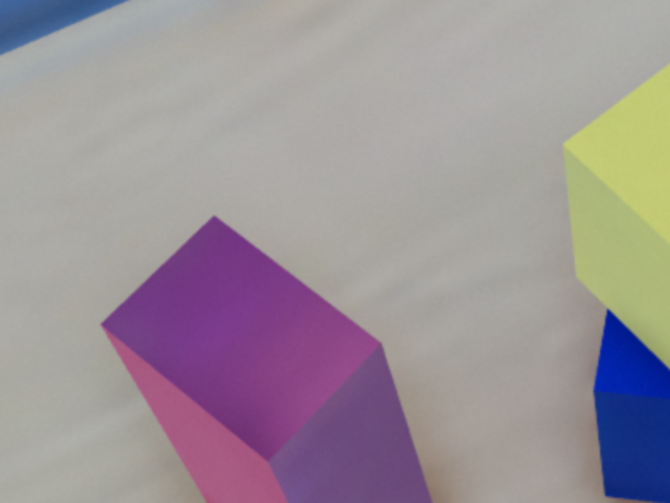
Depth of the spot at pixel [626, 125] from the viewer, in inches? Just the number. 7.4
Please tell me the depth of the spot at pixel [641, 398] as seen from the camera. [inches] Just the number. 8.1
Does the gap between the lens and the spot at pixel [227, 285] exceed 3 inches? Yes
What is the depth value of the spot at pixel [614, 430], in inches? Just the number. 8.5
